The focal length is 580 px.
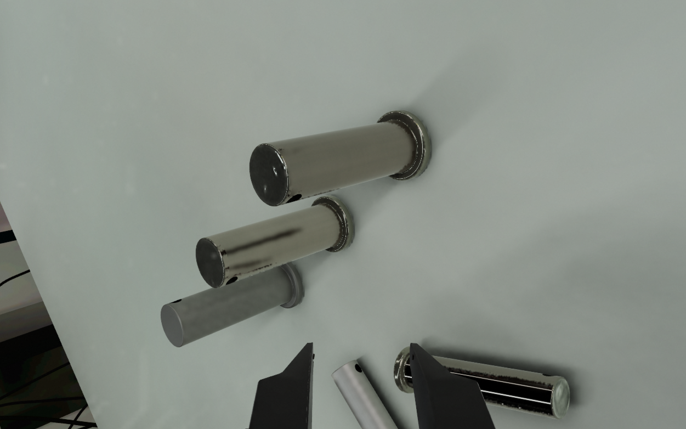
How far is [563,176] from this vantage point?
17.9 cm

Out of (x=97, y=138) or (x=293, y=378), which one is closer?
(x=293, y=378)

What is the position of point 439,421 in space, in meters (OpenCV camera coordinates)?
(0.021, 0.045, 0.126)

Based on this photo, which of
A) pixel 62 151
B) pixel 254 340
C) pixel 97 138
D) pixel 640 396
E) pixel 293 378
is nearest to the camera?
pixel 293 378

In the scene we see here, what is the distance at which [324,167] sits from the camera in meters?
0.18

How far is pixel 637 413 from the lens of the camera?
17.9 cm

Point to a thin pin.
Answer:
(350, 379)

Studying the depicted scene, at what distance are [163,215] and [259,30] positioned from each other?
16.1 centimetres

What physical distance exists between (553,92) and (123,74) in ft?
0.95

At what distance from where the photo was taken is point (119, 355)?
49.8cm

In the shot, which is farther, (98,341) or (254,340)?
(98,341)

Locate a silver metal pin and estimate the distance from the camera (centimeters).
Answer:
(301, 238), 23.5 centimeters

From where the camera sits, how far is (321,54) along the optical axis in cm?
24.2

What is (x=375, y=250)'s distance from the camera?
245mm

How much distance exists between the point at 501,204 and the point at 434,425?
0.302 ft

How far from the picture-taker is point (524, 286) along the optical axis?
0.649ft

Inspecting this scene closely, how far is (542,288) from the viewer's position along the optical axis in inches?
7.60

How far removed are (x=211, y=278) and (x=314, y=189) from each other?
0.06m

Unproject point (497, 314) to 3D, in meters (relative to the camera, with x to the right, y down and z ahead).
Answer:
(0.055, 0.036, 0.208)
